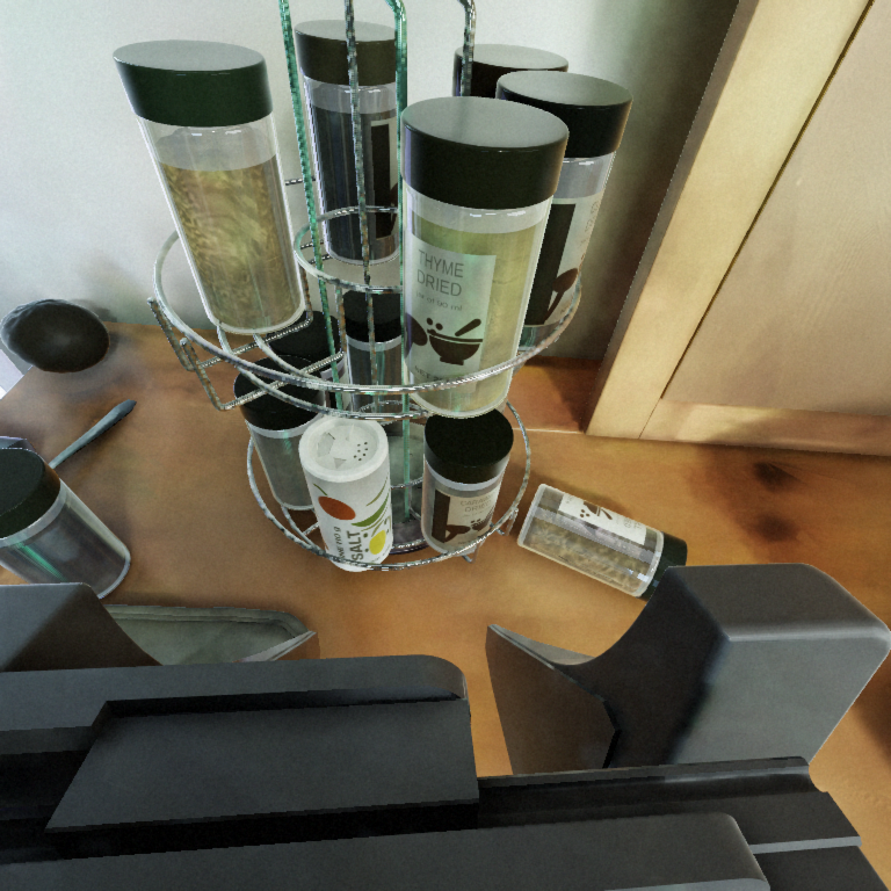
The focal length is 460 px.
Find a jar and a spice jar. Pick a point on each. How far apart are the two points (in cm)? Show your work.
Jar: at (193, 168), depth ~ 14.8 cm
Spice jar: at (468, 519), depth ~ 24.5 cm
Offset in the image plane ~ 15.9 cm
Depth offset = 24.5 - 14.8 = 9.7 cm
Distance = sqrt(offset in the image plane**2 + depth offset**2) = sqrt(15.9**2 + 9.7**2) = 18.6 cm
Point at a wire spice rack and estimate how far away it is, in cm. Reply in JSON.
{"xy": [404, 530], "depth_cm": 29.9}
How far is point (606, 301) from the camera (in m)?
0.39
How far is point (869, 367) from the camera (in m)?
0.31
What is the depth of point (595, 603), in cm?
28.4
